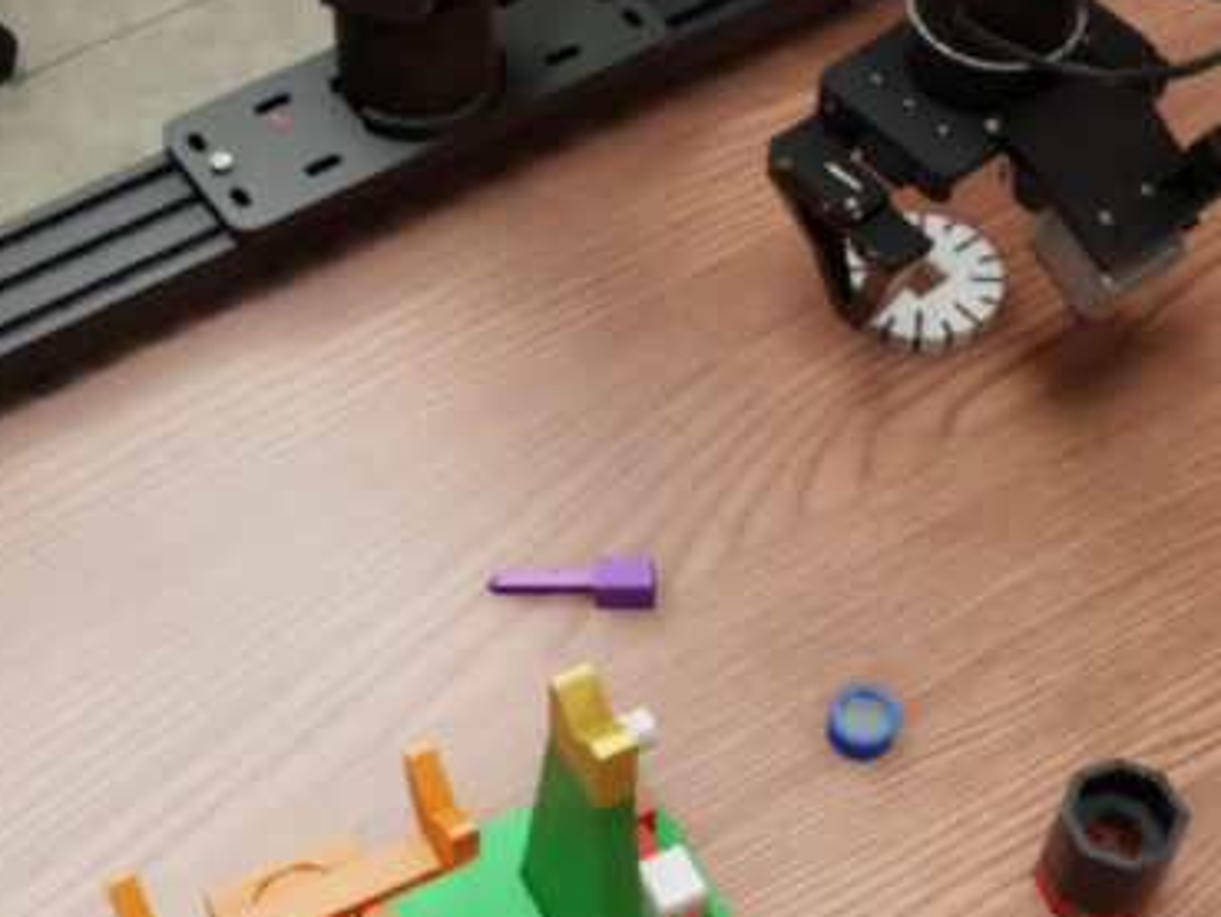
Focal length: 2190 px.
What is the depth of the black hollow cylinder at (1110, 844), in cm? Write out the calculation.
Actual size ≈ 5.1 cm
Edge pixels: (1082, 913), (1143, 768)
Apparent size = √((1143 − 1082)² + (913 − 768)²) = 157 px
Depth = focal length × actual size / apparent size = 2190 × 5.1 / 157 = 71.1 cm
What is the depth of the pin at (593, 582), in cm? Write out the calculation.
Actual size ≈ 6.1 cm
Edge pixels: (486, 582), (655, 582)
Apparent size = 655 − 486 = 169 px
Depth = focal length × actual size / apparent size = 2190 × 6.1 / 169 = 79.0 cm
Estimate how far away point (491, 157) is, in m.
0.878
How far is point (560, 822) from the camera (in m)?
0.629
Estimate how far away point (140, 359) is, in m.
0.850
